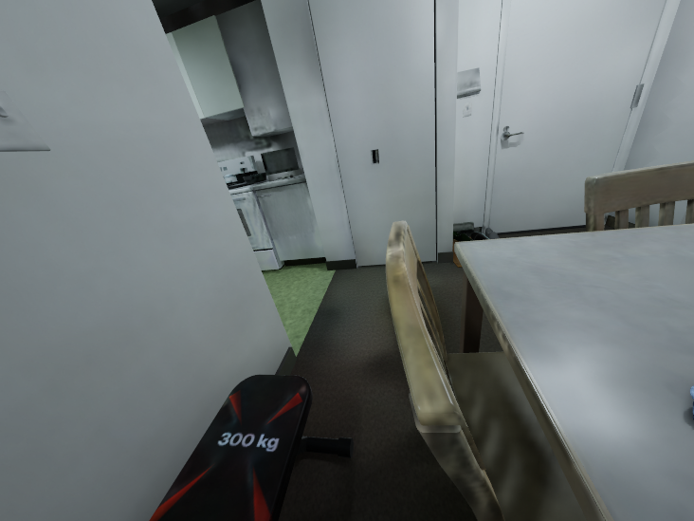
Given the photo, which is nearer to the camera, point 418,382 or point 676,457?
point 418,382

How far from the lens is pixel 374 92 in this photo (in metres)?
1.507

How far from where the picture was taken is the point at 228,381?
870 mm

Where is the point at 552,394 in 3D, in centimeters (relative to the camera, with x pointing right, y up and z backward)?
(25.6, -16.4, -27.1)

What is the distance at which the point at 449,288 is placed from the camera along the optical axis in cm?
166.3

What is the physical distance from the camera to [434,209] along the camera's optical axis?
1799 mm

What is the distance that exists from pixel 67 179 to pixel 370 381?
4.112 ft

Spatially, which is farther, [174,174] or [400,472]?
[400,472]

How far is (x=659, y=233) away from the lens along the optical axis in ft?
1.688

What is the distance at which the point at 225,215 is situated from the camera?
2.972ft

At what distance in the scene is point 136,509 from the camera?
1.890 feet

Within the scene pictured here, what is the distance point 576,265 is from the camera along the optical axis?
0.473 m

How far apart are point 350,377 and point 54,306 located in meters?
1.081

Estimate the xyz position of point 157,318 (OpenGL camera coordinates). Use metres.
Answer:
(-0.530, -0.160, -0.646)

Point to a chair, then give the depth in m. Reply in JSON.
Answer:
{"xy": [644, 187], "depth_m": 0.569}

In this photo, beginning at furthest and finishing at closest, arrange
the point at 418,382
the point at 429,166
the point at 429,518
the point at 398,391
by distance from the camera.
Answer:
the point at 429,166, the point at 398,391, the point at 429,518, the point at 418,382

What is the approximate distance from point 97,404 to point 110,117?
68.4cm

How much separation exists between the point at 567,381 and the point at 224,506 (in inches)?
28.03
